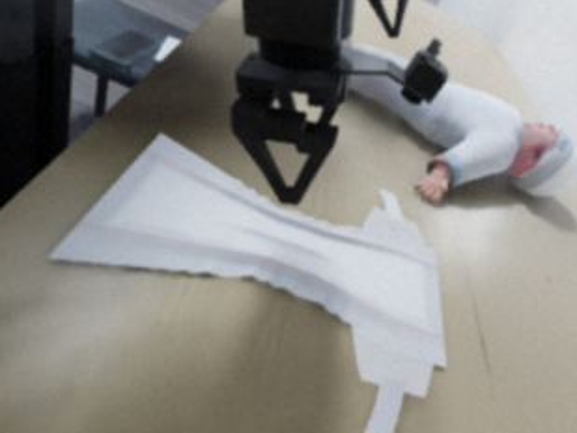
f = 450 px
The distance between the lens and the baby doll at x=480, y=144 is 62.3 cm.
The Euclidean distance from the white disposable diaper at x=161, y=211 to the baby doll at x=480, y=144 measures 44.7 cm.
Out of pixel x=226, y=174 and the white disposable diaper at x=161, y=211, closest to the camera is the white disposable diaper at x=161, y=211.
In the real scene, pixel x=559, y=167 and pixel x=458, y=256 are separated by 29.5 cm, point to point.
The depth at pixel x=458, y=256 is 52.1 cm.
The segment joining pixel x=398, y=51 and pixel x=475, y=150 has a length of 53.0 cm.
The range from the camera to pixel x=475, y=150 is 61.4 cm.
Comparing pixel x=559, y=167 and pixel x=398, y=51, the smaller distance from the camera belongs to pixel x=559, y=167.
